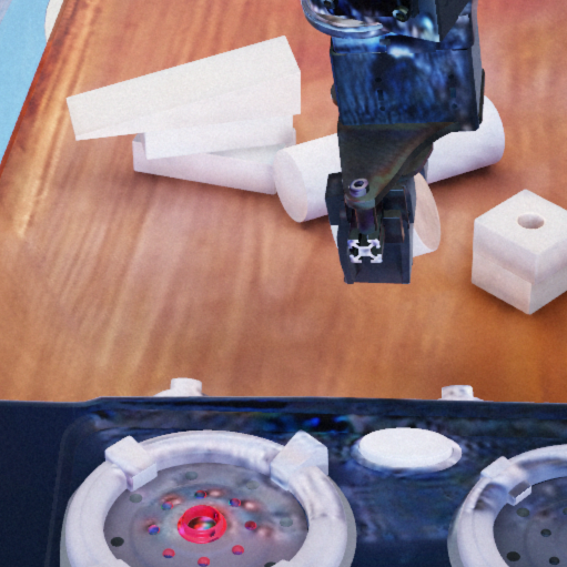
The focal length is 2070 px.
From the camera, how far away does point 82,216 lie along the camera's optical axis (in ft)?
2.697

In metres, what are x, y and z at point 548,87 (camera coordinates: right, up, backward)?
(0.115, 0.085, -0.899)

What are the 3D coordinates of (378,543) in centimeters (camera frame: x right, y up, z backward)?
(2.8, -7.7, -61.4)

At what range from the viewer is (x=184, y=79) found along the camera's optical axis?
82.8 cm

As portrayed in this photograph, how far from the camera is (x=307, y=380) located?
740 millimetres

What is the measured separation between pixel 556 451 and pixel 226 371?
152 mm

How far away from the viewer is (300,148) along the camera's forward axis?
31.79 inches

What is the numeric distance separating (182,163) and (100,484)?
0.240m

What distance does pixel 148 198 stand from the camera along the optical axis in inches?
32.77

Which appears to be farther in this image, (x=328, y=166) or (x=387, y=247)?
(x=328, y=166)

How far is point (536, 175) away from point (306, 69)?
0.126m

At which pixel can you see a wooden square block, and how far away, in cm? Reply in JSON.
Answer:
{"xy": [537, 249], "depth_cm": 75.1}

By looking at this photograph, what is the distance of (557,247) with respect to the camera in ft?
2.481

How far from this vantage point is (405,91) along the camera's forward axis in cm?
66.8

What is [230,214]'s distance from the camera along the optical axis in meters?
0.823

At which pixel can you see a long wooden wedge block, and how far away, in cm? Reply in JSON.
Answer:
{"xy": [204, 90], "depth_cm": 81.9}

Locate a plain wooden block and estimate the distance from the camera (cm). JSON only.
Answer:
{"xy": [543, 295], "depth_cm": 76.9}

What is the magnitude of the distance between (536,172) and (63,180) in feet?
0.631

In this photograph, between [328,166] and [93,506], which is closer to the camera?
[93,506]

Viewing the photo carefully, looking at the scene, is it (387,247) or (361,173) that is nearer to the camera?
(361,173)
